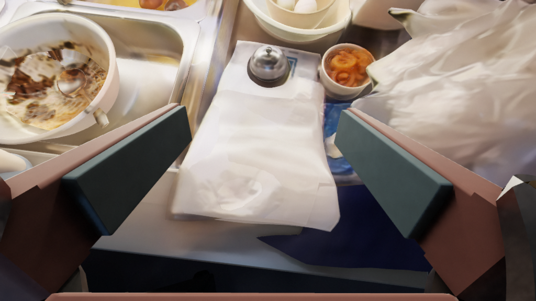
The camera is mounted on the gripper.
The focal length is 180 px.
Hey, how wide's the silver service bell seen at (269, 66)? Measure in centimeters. roughly 8.3 cm
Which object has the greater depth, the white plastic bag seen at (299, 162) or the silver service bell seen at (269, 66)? the silver service bell
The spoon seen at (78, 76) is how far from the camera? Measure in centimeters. roughly 32.9 cm
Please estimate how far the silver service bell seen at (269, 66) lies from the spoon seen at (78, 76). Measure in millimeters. roughly 358 mm
